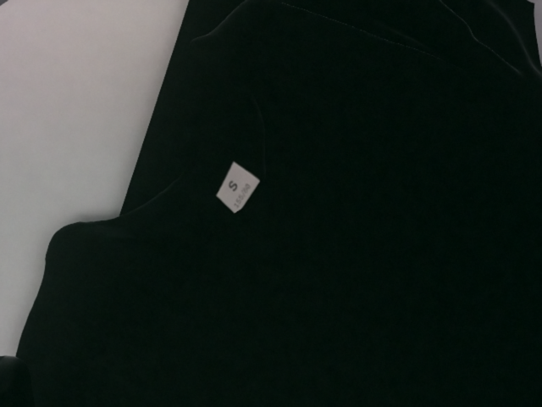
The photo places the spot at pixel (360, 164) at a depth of 38.1 centimetres.
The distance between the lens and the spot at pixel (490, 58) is 45.2 centimetres.
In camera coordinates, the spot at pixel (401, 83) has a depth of 42.2 centimetres.
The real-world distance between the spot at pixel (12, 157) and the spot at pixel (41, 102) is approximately 3.8 centimetres.
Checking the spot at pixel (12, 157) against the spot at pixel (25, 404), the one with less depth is the spot at pixel (25, 404).
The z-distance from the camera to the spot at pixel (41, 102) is 34.8 centimetres.
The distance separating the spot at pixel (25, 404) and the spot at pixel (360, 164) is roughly 28.9 centimetres.
